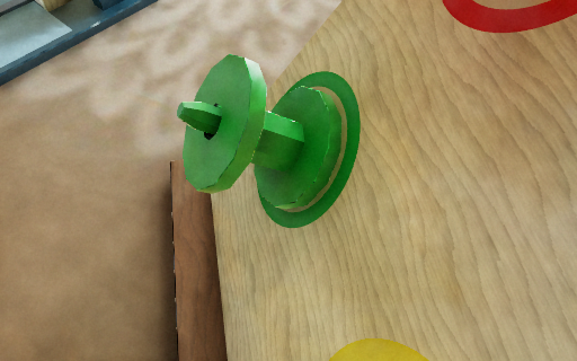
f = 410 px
**Question:** checking depth order, the empty green spool located at (300, 135) or the surface at (239, 251) nearer the camera?
**Answer:** the empty green spool located at (300, 135)

**Question:** How far would I have to move to get from the empty green spool located at (300, 135) to the surface at (429, 301) in a straight line?
**Answer:** 7.2 cm

**Question:** Check which of the surface at (342, 272) and the surface at (326, 90) is farther from the camera.
**Answer:** the surface at (326, 90)

**Question:** For the surface at (211, 158) and the surface at (498, 100), how much farther from the camera is the first?
**Answer:** 3.3 cm

**Question:** The surface at (429, 301) is less than 20 cm from camera, true? Reply YES or NO.
**Answer:** YES

**Question:** Quick sanity check: the surface at (41, 99) more than 20 cm out from the camera? Reply YES or NO.
**Answer:** YES

